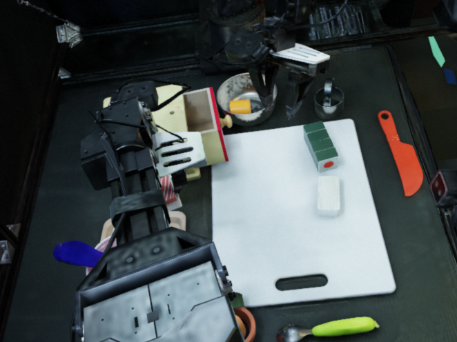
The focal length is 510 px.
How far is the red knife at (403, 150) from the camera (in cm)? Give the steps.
Actual size: about 4.2 cm
Edge pixels: (392, 154), (413, 147)
Size in pixels = sqrt((413 - 392)^2 + (154 - 147)^2) = 22 px
Depth = focal length * actual size / size in pixels = 510 * 4.2 / 22 = 97.4 cm
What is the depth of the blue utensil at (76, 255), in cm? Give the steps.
Actual size: about 3.4 cm
Edge pixels: (74, 265), (81, 241)
Size in pixels = sqrt((81 - 74)^2 + (265 - 241)^2) = 25 px
Depth = focal length * actual size / size in pixels = 510 * 3.4 / 25 = 69.4 cm
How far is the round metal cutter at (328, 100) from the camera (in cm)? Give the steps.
Actual size: about 8.2 cm
Edge pixels: (328, 77), (328, 119)
Size in pixels = 119 - 77 = 42 px
Depth = focal length * actual size / size in pixels = 510 * 8.2 / 42 = 99.6 cm
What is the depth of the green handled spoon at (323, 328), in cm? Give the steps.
Actual size: about 14.2 cm
Edge pixels: (276, 337), (373, 320)
Size in pixels = sqrt((373 - 276)^2 + (337 - 320)^2) = 98 px
Depth = focal length * actual size / size in pixels = 510 * 14.2 / 98 = 73.9 cm
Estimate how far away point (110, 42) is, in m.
1.265
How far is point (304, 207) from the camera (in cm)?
88.2
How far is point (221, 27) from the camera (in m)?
1.068
